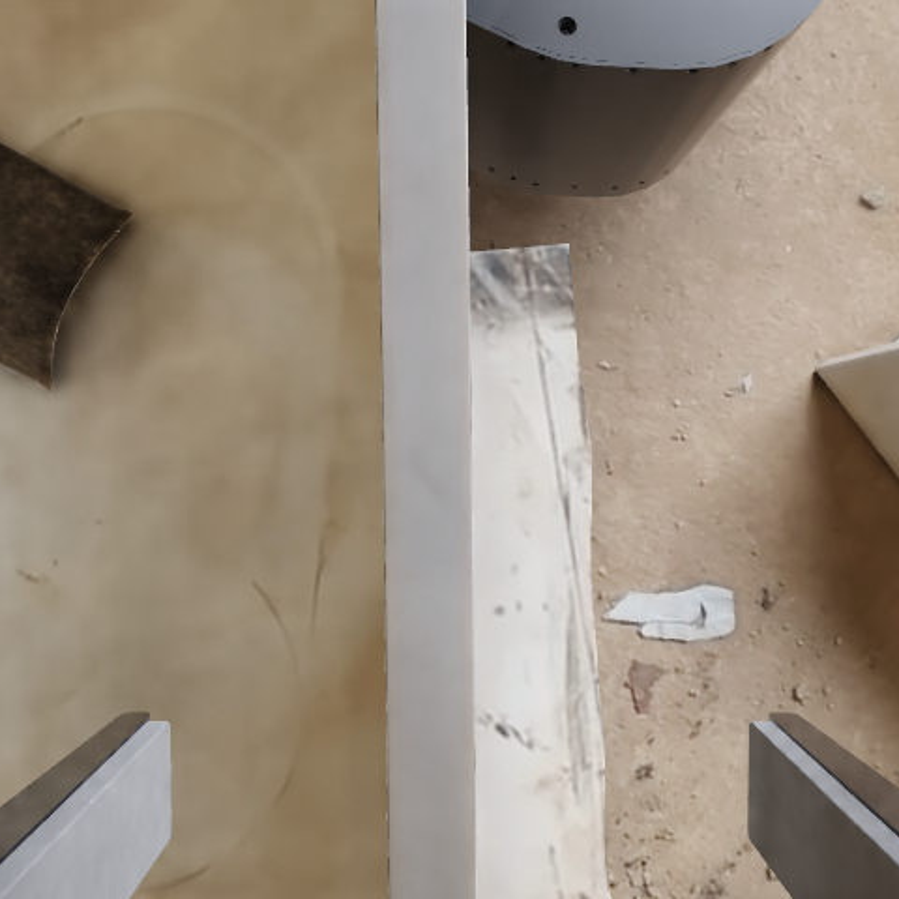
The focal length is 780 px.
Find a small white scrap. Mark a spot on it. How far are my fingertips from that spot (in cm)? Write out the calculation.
Where the fingertips would meet: pixel (459, 778), depth ~ 11.3 cm
Small white scrap: pixel (714, 609), depth ~ 92.7 cm
Ahead = object depth - fingertip depth = 92.7 - 11.3 = 81.4 cm
Right of the fingertips ~ 31.5 cm
Down from the fingertips ~ 14.3 cm
Total distance = sqrt(ahead**2 + right**2 + down**2) = sqrt(81.4**2 + 31.5**2 + 14.3**2) = 88.4 cm
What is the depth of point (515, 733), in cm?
38.4
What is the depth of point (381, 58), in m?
0.15
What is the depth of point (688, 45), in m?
0.51
